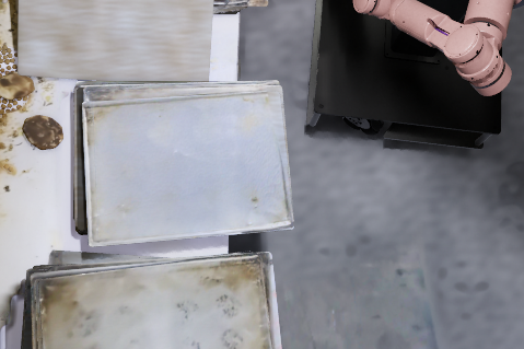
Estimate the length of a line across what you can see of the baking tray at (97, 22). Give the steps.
Physical size ~ 42.9 cm
Edge pixels: (18, 5), (213, 16)
Size in pixels = sqrt((213 - 18)**2 + (16 - 5)**2) = 195 px
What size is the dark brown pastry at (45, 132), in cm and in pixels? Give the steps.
Physical size ~ 8.3 cm
Edge pixels: (24, 132), (63, 132)
Size in pixels = 63 - 24 = 39 px
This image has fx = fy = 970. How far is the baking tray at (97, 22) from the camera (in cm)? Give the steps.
Depth = focal length * physical size / size in pixels = 970 * 42.9 / 195 = 213.4 cm
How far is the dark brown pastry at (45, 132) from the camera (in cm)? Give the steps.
Depth = focal length * physical size / size in pixels = 970 * 8.3 / 39 = 206.4 cm
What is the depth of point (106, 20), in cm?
218.5
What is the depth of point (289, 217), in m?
2.13
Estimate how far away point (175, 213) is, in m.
2.08
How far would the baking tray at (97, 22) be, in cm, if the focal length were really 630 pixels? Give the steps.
Depth = focal length * physical size / size in pixels = 630 * 42.9 / 195 = 138.6 cm
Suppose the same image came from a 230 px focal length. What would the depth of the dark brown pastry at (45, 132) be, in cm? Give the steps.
Depth = focal length * physical size / size in pixels = 230 * 8.3 / 39 = 48.9 cm
